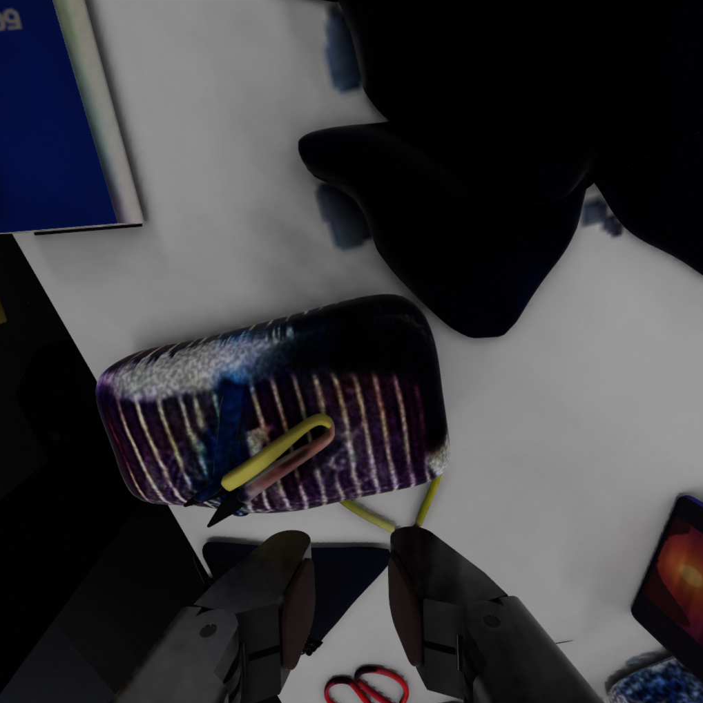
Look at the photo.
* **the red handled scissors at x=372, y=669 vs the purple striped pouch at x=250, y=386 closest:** The purple striped pouch.
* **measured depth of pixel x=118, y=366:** 22.1 centimetres.
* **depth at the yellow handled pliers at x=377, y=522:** 31.9 centimetres.
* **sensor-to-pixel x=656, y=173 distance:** 20.6 centimetres.
